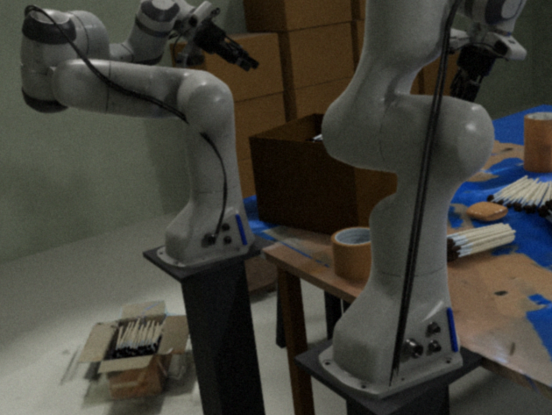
Of the spot at (516, 298) and the spot at (293, 168), which has the smaller depth? Answer in a sentence.
It looks like the spot at (516, 298) is nearer.

Roughly how far is the spot at (252, 289) from the spot at (272, 143) in the actual scene, in m? Answer in a sentence.
My estimate is 1.44 m.

What's the depth to the spot at (364, 332), in m? Answer in a sentence.
I'd estimate 0.90 m.

Between the spot at (237, 189) and the spot at (252, 289), which is nearer the lens? Tell me briefly.
Closer: the spot at (237, 189)

how far apart the spot at (364, 332) and the spot at (237, 189)
(in m) Tell me briefly.
0.59 m or so.

Give me the range from the camera to the spot at (272, 143). (in m) Tell me briefly.
1.47 m.

